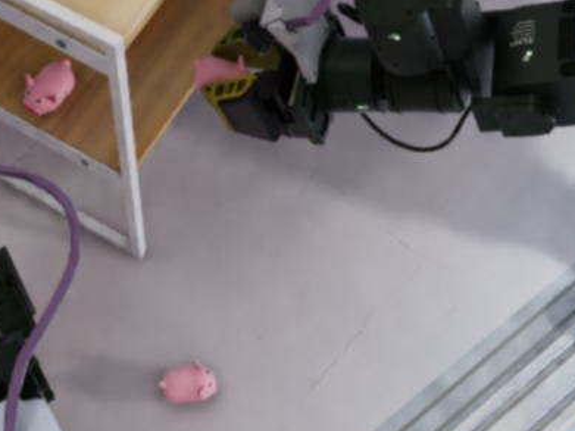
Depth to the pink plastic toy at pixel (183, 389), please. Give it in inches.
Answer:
37.1 inches
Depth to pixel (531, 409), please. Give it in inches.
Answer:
38.8 inches
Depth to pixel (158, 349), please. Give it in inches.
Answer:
38.7 inches
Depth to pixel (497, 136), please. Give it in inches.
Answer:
43.4 inches
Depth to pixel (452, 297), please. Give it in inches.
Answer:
40.4 inches
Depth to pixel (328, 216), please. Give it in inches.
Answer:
41.4 inches
